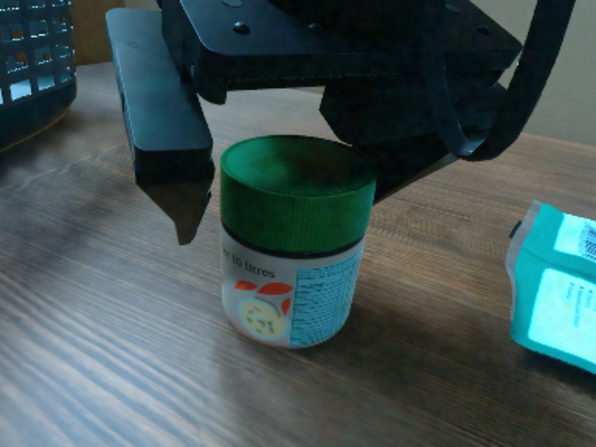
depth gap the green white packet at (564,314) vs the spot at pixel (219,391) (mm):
38
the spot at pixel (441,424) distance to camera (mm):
168
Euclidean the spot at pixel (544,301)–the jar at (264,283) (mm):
148
